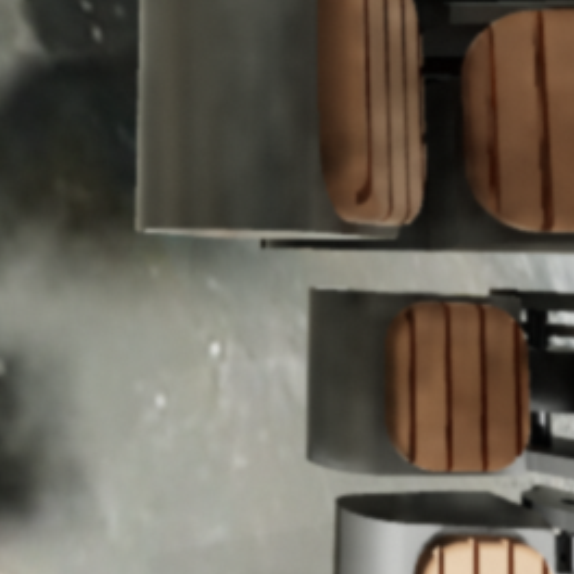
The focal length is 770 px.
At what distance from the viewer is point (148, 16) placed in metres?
0.04

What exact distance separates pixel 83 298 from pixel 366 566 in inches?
2.85

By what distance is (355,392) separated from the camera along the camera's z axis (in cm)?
9.1

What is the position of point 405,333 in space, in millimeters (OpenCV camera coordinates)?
(12, 4, 89)

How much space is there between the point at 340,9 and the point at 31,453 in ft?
0.36

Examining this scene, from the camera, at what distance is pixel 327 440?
0.302 feet

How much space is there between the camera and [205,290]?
0.543 ft

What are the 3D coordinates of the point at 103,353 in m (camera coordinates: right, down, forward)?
(-0.035, 0.012, 0.146)

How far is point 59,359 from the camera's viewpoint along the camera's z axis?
139 mm

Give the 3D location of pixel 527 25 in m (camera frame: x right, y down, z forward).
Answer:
(0.019, -0.021, 0.063)

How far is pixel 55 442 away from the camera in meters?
0.14

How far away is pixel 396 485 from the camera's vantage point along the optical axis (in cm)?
20.0

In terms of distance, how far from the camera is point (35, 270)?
0.450 feet

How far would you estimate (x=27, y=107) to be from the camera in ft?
0.46
